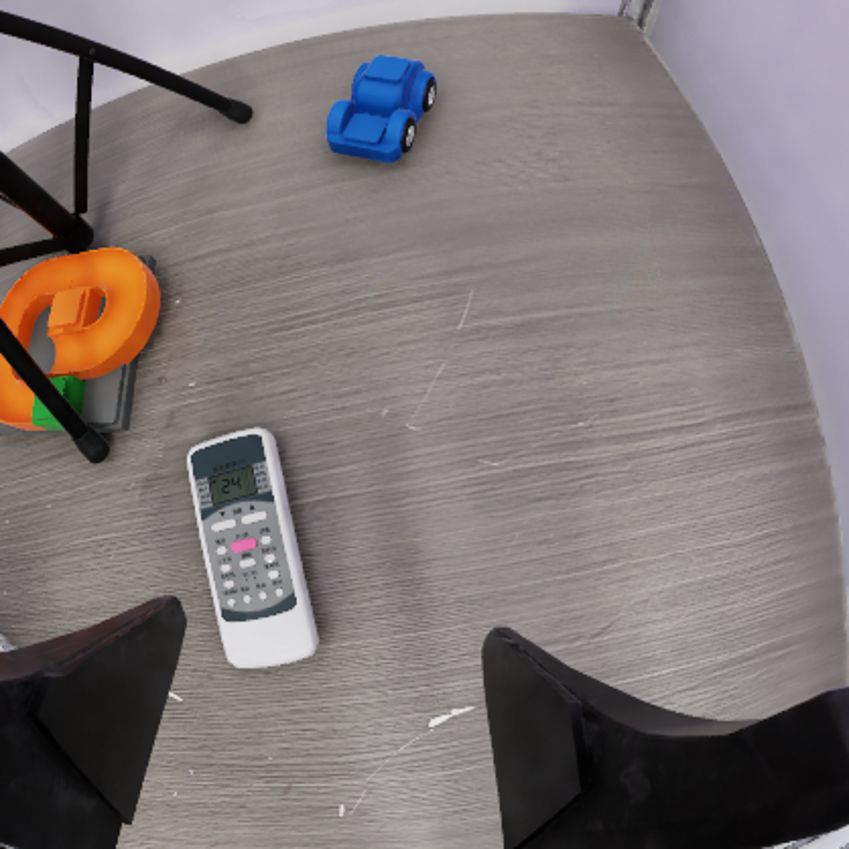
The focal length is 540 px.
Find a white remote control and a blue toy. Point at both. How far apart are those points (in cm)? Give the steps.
White remote control: at (267, 594), depth ≈ 28.9 cm
Blue toy: at (378, 135), depth ≈ 31.0 cm
Offset in the image plane ≈ 30.4 cm
Depth offset = 31.0 − 28.9 = 2.1 cm
Straight-line distance = √(offset in the image plane² + depth offset²) = √(30.4² + 2.1²) = 30.5 cm
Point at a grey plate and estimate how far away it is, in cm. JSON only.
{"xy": [104, 415], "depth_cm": 31.9}
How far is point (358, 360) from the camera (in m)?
0.316
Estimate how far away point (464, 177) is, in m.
0.323
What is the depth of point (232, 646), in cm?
28.8
